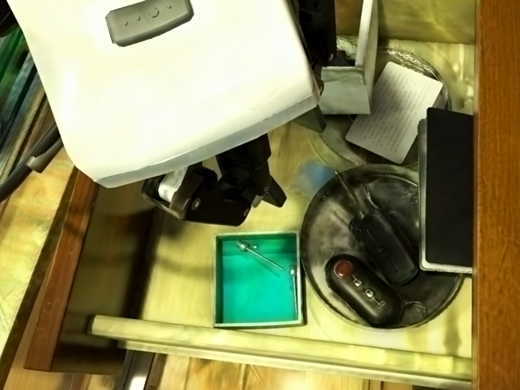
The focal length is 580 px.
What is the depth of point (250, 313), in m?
0.453
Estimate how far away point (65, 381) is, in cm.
137.7
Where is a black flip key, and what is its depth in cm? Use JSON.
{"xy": [387, 251], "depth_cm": 44.1}
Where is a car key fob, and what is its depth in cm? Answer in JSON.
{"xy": [380, 299], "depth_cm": 43.2}
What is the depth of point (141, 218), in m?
0.464
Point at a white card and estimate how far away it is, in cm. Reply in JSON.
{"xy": [401, 118], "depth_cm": 49.9}
